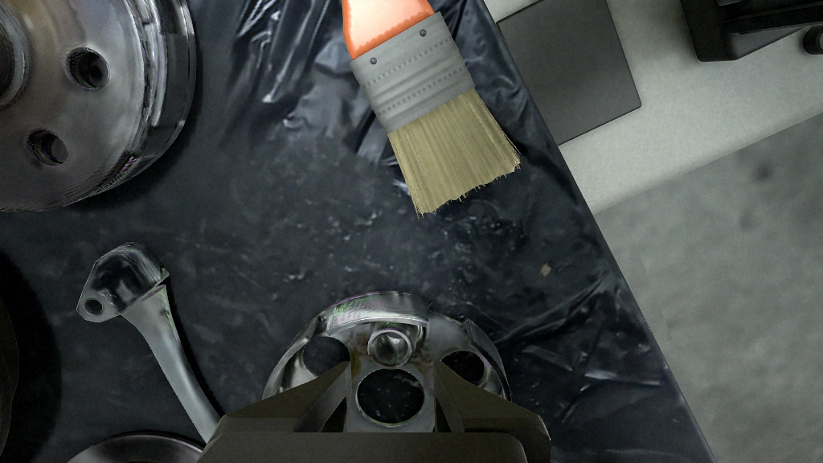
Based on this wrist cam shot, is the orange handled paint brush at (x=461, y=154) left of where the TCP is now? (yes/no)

no

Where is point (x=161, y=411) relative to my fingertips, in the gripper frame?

112 mm left, 42 mm down and 35 mm forward

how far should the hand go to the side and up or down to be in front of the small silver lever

118 mm left and 28 mm up

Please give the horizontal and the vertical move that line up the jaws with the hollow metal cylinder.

6 mm left and 1 mm up

